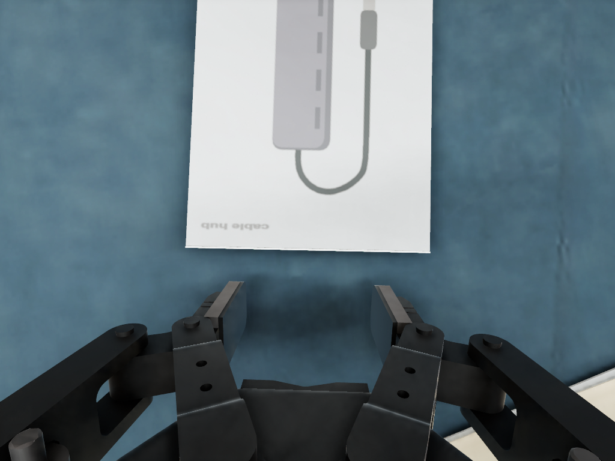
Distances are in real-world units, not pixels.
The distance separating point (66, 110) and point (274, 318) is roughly 0.151 m.
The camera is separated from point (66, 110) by 0.174 m.
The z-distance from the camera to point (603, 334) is 0.164 m.
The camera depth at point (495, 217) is 0.168 m.
